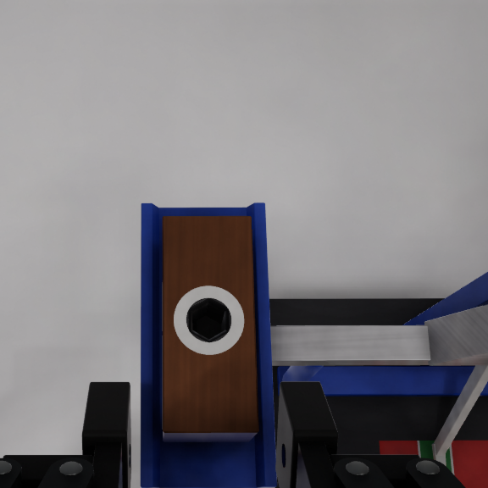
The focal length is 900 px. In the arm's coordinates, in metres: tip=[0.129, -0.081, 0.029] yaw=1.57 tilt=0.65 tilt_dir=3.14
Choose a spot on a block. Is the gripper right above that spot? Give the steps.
Block: at (219, 264)
Going straight down, the gripper lands at: (200, 432)
Gap right in the picture ≈ 0.004 m
Gap up in the picture ≈ 0.033 m
Picture right, in the arm's axes = (cos(yaw), sin(yaw)) = (cos(1.57), sin(1.57)) = (0.001, 1.000)
Picture up, in the arm's axes = (-sin(yaw), cos(yaw)) = (-1.000, 0.001)
Move = gap right · picture right + gap up · picture up = 0.004 · (0.001, 1.000) + 0.033 · (-1.000, 0.001) = (-0.033, 0.004) m
Target = tip + move = (0.129, -0.081) + (-0.033, 0.004) = (0.096, -0.077) m
Length of the move = √((-0.033)² + 0.004²) = 0.033 m
Lined up (within 0.02 m)? 0.033 ≥ 0.02, so no
